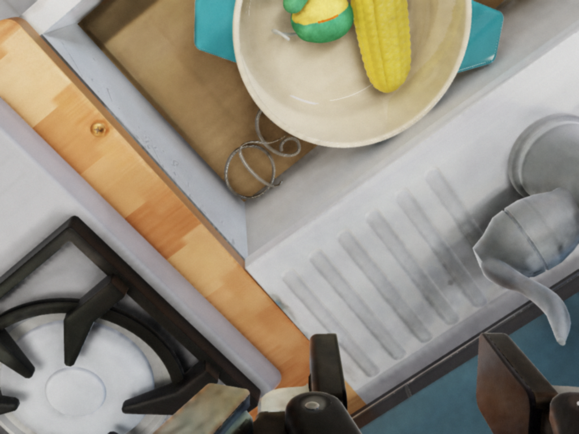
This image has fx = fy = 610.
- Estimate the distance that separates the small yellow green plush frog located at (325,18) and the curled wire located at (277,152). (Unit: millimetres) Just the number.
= 92
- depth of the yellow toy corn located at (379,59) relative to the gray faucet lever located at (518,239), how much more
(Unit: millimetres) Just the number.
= 88
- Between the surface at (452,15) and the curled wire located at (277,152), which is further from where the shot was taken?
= curled wire located at (277,152)
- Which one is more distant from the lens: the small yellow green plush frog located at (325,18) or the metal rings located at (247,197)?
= metal rings
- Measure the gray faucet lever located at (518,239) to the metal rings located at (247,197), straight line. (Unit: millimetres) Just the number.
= 190
